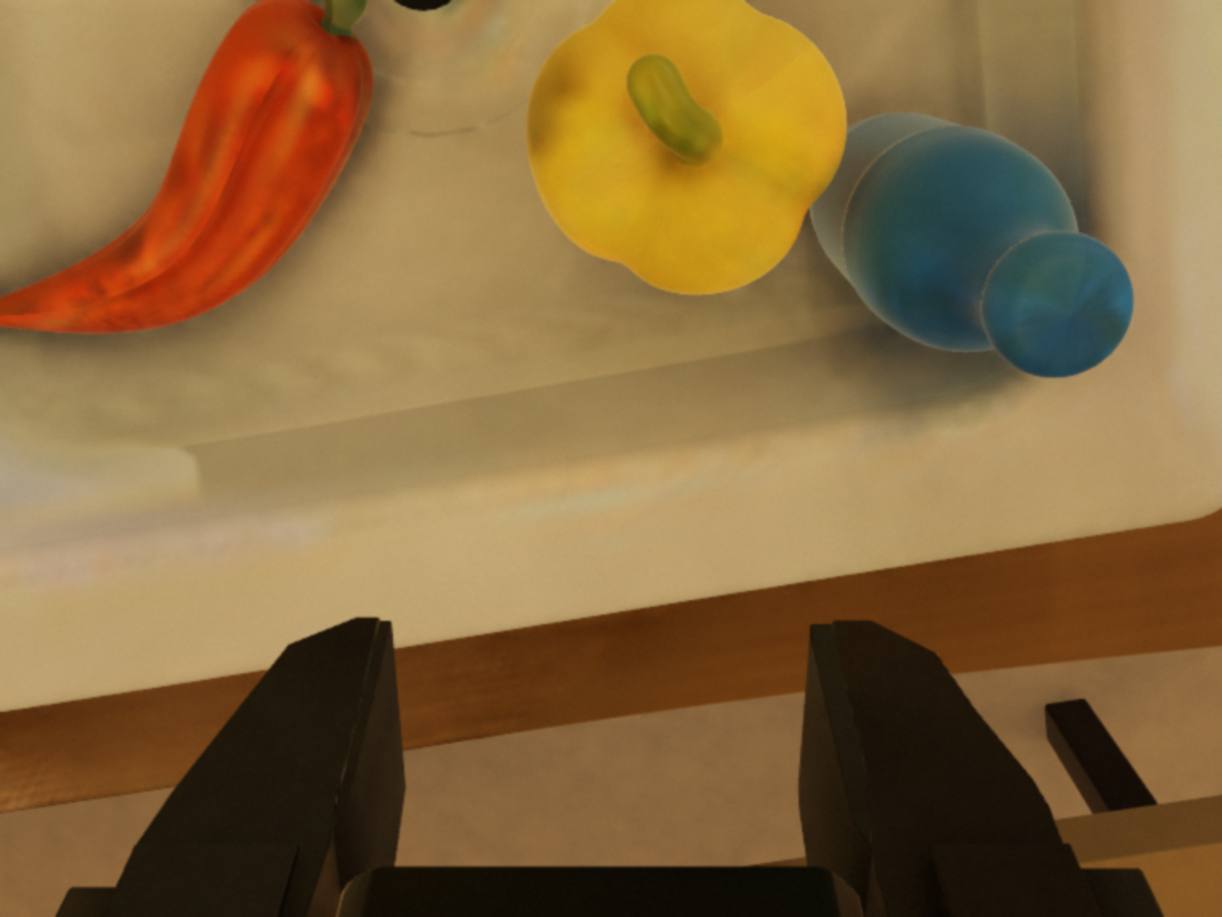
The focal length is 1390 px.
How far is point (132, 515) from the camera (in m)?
0.233
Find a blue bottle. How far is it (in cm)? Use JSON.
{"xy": [1039, 284], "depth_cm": 16.4}
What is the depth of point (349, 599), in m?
0.229
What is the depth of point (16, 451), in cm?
26.2
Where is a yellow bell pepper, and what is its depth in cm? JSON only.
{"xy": [692, 110], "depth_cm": 19.1}
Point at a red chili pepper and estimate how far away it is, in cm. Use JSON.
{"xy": [269, 148], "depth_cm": 23.6}
